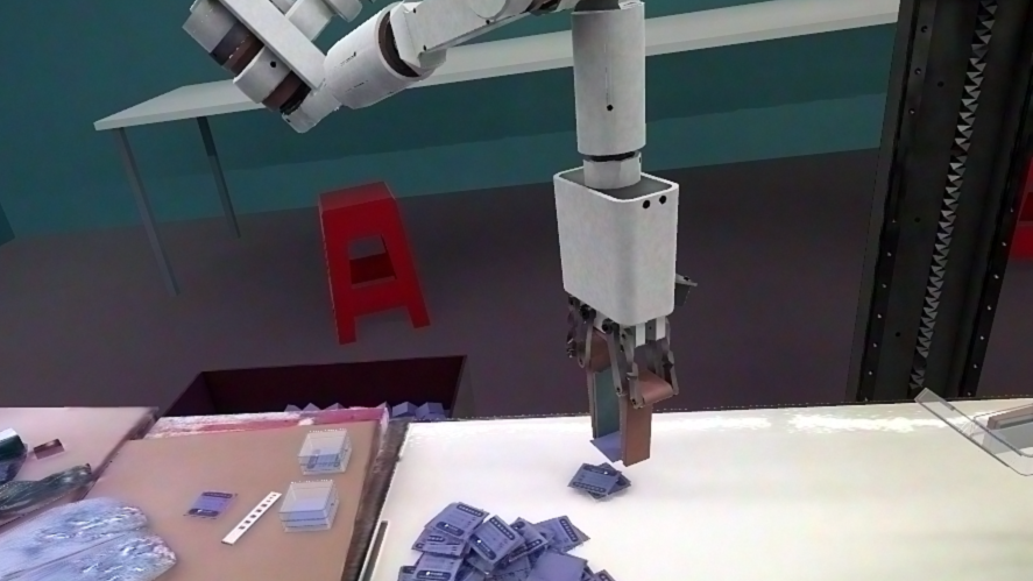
Input: Find the depth of the clear plastic box near <297, 502>. (in m) Number only.
Output: 0.562
Input: width of the clear plastic box near <297, 502>? (in m) Number only.
Output: 0.046
Input: What's the range from the camera to the card near <461, 519>? (in m) Number only.
Output: 0.550
